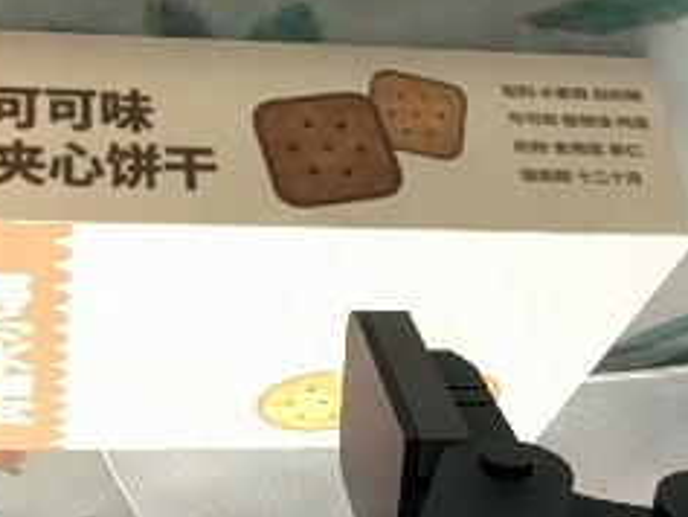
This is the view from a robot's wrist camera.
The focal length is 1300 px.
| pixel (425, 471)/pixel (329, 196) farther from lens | Pixel (329, 196). |
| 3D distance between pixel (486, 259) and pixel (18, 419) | 5 inches. |
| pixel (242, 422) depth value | 12 inches. |
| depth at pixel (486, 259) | 10 inches. |
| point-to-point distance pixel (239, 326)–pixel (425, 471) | 6 inches. |
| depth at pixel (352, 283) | 10 inches. |
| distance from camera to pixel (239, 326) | 11 inches. |
